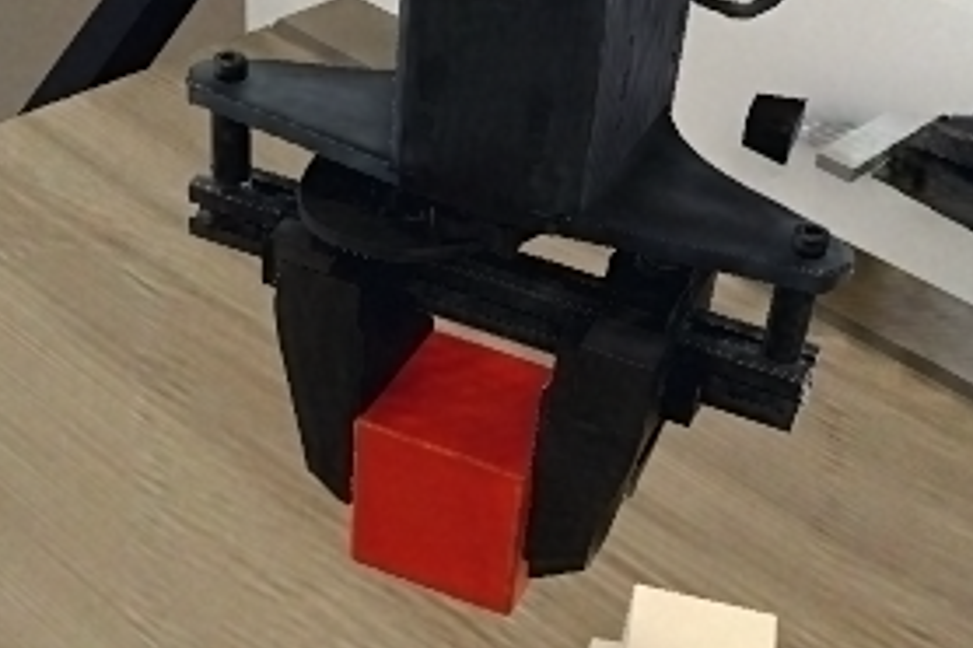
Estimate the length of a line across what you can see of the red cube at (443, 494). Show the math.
True span ≈ 4.2 cm
Endpoints: (434, 589), (459, 336)
Span in pixels = √((459 - 434)² + (589 - 336)²) = 254 px
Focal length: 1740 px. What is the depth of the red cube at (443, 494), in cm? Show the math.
Distance from the camera = focal length × true span / span in pixels = 1740 × 4.2 / 254 = 28.8 cm
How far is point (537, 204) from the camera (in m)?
0.239
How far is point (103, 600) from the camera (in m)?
0.395
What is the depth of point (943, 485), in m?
0.451
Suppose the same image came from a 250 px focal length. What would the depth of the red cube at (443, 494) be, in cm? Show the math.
Distance from the camera = focal length × true span / span in pixels = 250 × 4.2 / 254 = 4.1 cm
